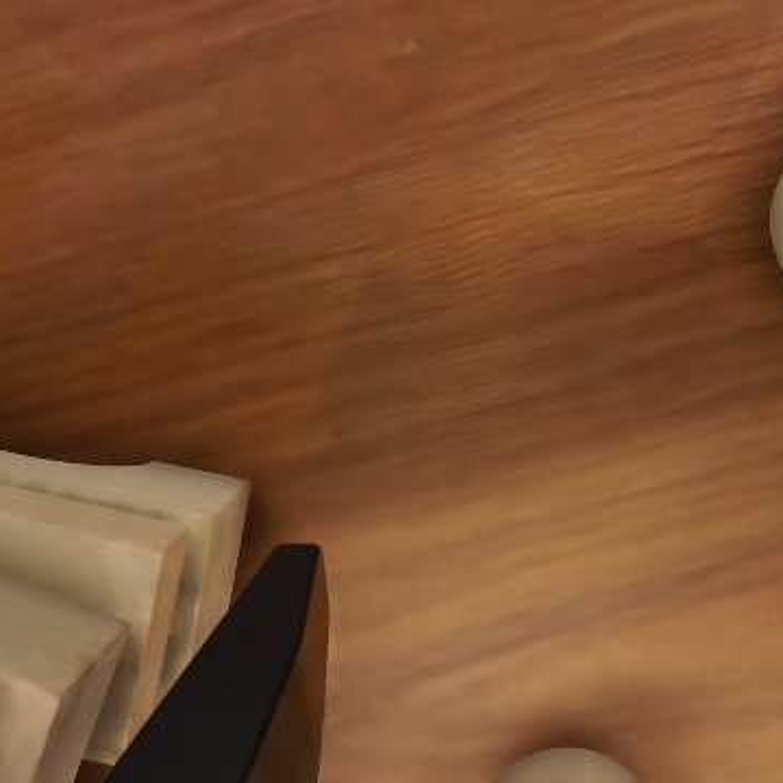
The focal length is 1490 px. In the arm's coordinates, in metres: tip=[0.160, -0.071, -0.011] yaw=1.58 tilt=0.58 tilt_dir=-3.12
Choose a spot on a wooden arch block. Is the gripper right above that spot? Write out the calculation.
Wooden arch block: pixel (199, 492)
Where the gripper would land: (593, 436)
Error right in the picture ≈ -0.058 m
Error up in the picture ≈ -0.005 m
Picture right, in the arm's axes = (cos(yaw), sin(yaw)) = (cos(1.58), sin(1.58)) = (-0.009, 1.000)
Picture up, in the arm's axes = (-sin(yaw), cos(yaw)) = (-1.000, -0.009)
Move = error right * picture right + error up * picture up = -0.058 * (-0.009, 1.000) + (-0.005) * (-1.000, -0.009) = (0.006, -0.058) m
Target = tip + move = (0.160, -0.071) + (0.006, -0.058) = (0.166, -0.129) m
Distance to move = sqrt(0.006^2 + (-0.058)^2) = 0.058 m
Lined up (within 0.02 m)? 0.058 >= 0.02, so no
